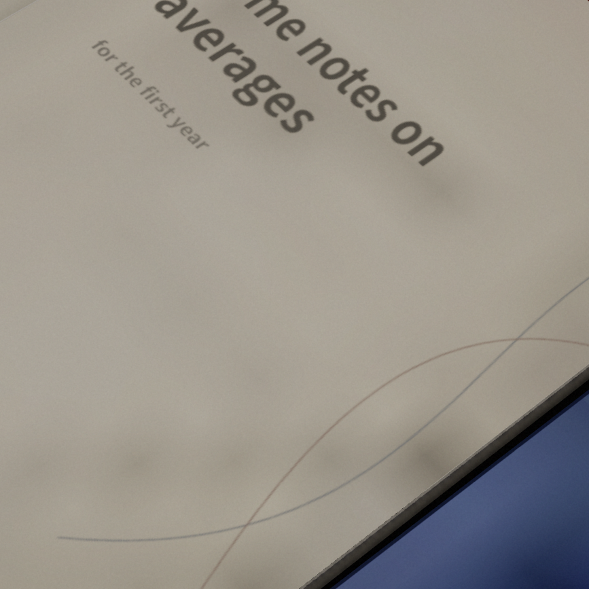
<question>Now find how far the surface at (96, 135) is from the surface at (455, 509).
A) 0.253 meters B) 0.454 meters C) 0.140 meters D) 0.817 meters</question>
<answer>C)</answer>
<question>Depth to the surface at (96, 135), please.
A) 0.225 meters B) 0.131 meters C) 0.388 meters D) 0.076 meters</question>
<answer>C)</answer>
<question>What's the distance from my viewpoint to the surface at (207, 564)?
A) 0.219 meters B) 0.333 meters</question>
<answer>B)</answer>
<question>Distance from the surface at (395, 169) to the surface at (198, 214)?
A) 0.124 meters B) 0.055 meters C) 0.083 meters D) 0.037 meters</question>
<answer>B)</answer>
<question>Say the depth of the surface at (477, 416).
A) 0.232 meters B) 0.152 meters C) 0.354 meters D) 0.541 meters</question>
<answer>C)</answer>
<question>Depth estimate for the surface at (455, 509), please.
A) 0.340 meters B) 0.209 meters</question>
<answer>A)</answer>
